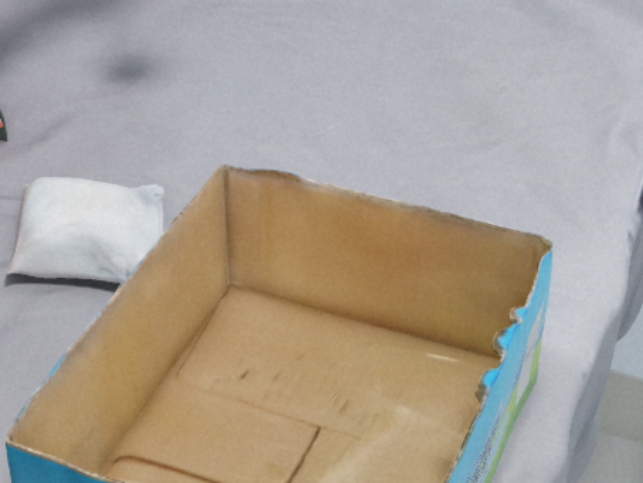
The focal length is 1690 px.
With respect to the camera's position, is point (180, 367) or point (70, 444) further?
point (180, 367)

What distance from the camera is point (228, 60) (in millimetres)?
1616

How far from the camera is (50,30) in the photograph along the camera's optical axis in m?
1.629

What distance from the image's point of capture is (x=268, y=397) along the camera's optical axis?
1208 millimetres

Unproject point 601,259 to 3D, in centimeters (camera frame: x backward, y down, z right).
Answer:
(-139.5, 1.5, 23.1)

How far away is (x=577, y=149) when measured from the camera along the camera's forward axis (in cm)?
152.0

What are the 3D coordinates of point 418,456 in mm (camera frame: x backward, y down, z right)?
(-1161, 148, 67)

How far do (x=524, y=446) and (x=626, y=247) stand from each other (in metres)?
0.272

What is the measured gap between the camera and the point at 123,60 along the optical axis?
5.238 ft

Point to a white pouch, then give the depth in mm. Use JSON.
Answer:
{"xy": [95, 233], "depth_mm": 1278}

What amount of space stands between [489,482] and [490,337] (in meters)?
0.131

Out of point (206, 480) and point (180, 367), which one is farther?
point (180, 367)

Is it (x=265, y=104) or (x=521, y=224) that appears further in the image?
(x=265, y=104)

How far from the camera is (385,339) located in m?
1.268

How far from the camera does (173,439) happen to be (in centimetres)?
116.8

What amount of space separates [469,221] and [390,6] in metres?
0.552

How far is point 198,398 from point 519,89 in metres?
0.543

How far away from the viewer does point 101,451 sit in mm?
1133
